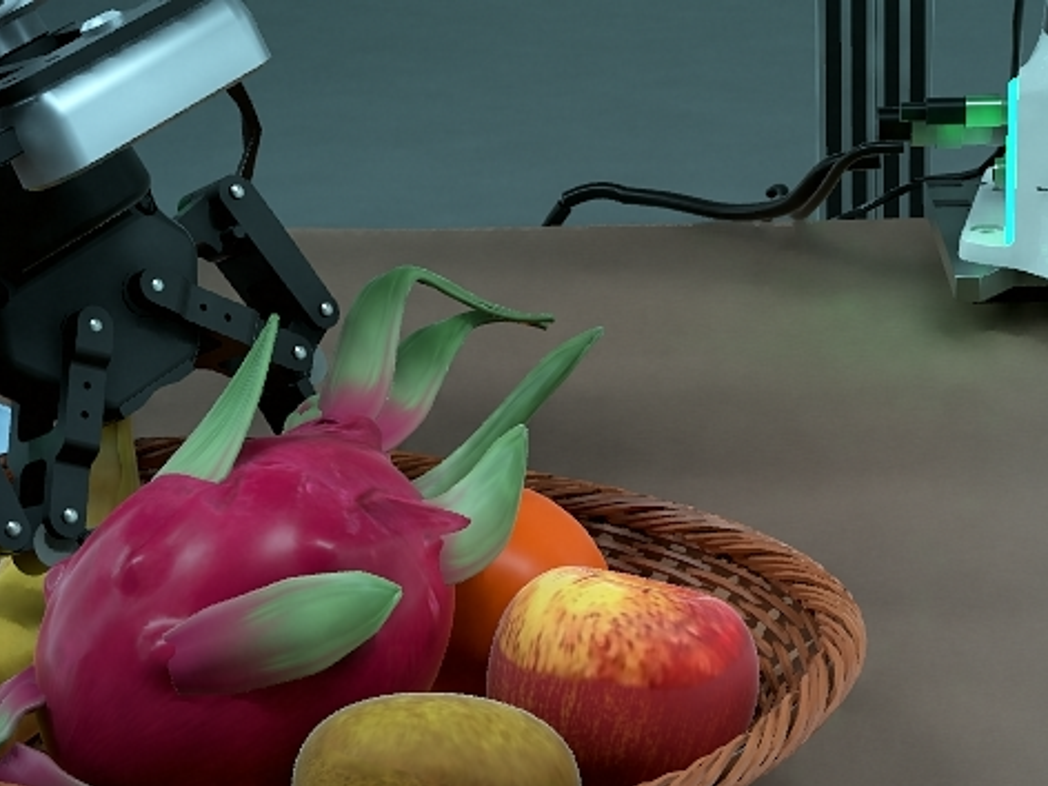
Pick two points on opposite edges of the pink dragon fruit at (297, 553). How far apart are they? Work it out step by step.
Real size ≈ 9.0 cm
Edges: (154, 477), (450, 634)
Size in the image = √((450 − 154)² + (634 − 477)²) = 335 px
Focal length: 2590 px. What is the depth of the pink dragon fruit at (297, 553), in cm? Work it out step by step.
Depth = focal length × real size / size in the image = 2590 × 9.0 / 335 = 69.6 cm
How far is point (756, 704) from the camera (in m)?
0.712
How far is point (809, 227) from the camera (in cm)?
136.6
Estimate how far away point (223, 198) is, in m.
0.819
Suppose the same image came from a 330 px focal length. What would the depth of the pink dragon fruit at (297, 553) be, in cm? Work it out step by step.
Depth = focal length × real size / size in the image = 330 × 9.0 / 335 = 8.9 cm
